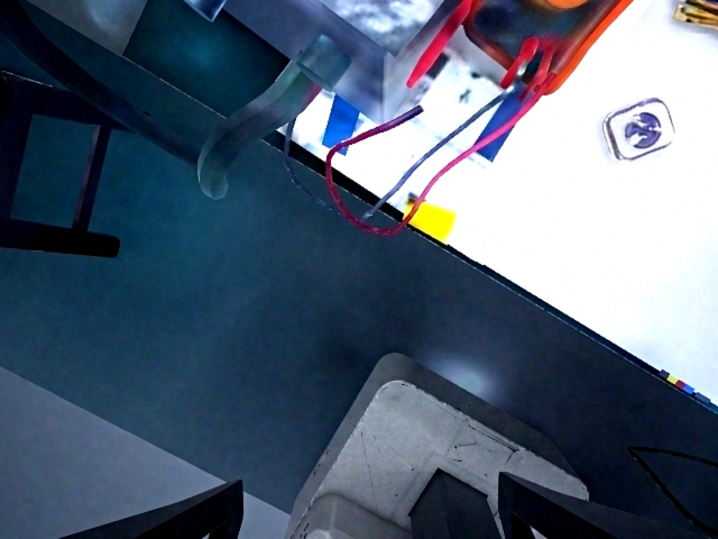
direct distance the white case @ (644, 129)–the point at (362, 51) ... 22.8cm
direct distance the point at (33, 109)–the point at (644, 529) ... 99.1cm
direct distance the point at (349, 91)–the point at (100, 237) ... 96.5cm
direct distance the point at (444, 515)–the point at (440, 472) ... 12.9cm
